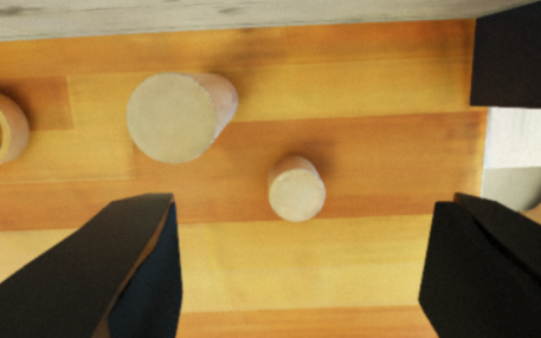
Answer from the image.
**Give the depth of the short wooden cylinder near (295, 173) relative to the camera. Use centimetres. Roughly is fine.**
The depth is 18 centimetres.

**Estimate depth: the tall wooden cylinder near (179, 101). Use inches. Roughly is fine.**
The camera is 4 inches from the tall wooden cylinder near (179, 101).

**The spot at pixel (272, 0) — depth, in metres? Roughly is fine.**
I'd estimate 0.13 metres.

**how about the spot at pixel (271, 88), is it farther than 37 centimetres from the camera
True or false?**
False

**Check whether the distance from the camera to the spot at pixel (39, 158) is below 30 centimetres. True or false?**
True

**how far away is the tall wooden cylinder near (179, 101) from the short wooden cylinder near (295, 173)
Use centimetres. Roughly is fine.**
8 centimetres or so.

